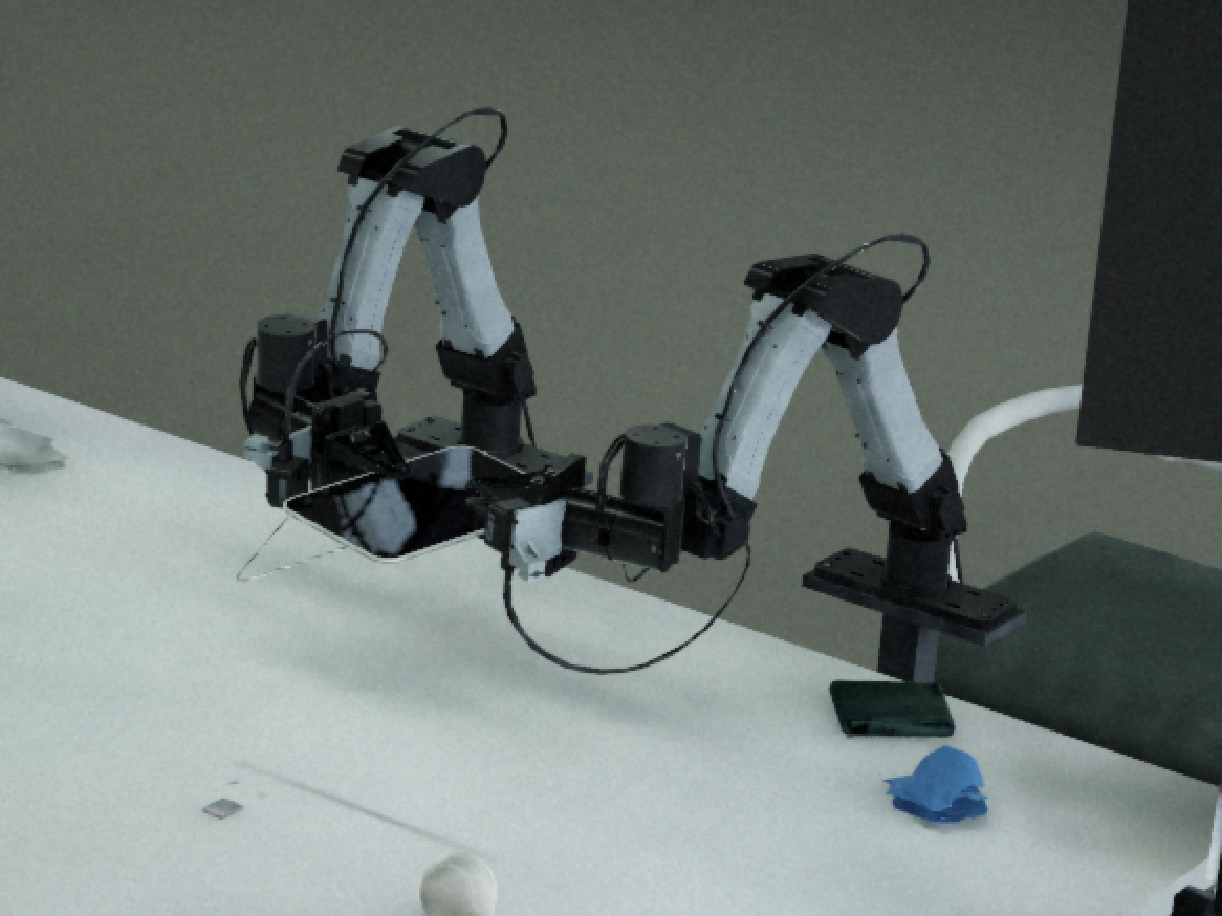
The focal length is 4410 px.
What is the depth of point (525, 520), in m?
3.962
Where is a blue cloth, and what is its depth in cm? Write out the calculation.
Pixel: (954, 774)
Edge pixels: (893, 804), (980, 775)
Size in the image = √((980 − 893)² + (804 − 775)²) = 92 px
Real size ≈ 8.6 cm
Distance = focal length × real size / size in the image = 4410 × 8.6 / 92 = 412.2 cm
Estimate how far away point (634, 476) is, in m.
3.960
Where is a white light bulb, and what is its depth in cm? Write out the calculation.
Pixel: (451, 904)
Edge pixels: (421, 909), (494, 904)
Size in the image = √((494 − 421)² + (909 − 904)²) = 73 px
Real size ≈ 6.1 cm
Distance = focal length × real size / size in the image = 4410 × 6.1 / 73 = 368.5 cm
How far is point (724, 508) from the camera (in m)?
4.020
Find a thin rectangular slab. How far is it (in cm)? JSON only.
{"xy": [422, 504], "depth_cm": 411.1}
